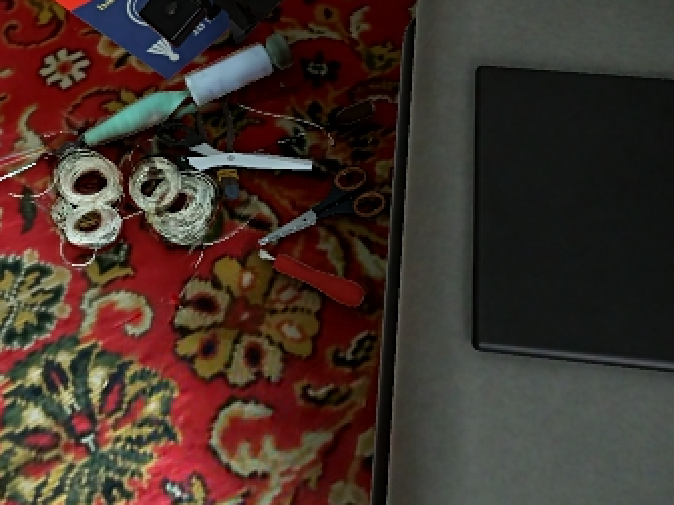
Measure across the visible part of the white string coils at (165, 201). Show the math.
Physical span ≈ 7.7 cm
Endpoints: (128, 188), (213, 219)
Span in the image = √((213 − 128)² + (219 − 188)²) = 90 px
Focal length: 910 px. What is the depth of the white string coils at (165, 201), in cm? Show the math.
Distance from the camera = focal length × physical span ÷ span in the image = 910 × 7.7 ÷ 90 = 77.9 cm
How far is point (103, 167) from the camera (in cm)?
79.6
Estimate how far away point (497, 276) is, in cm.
51.7
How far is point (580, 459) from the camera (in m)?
0.465
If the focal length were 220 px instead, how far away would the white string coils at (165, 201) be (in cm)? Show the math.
Distance from the camera = focal length × physical span ÷ span in the image = 220 × 7.7 ÷ 90 = 18.8 cm
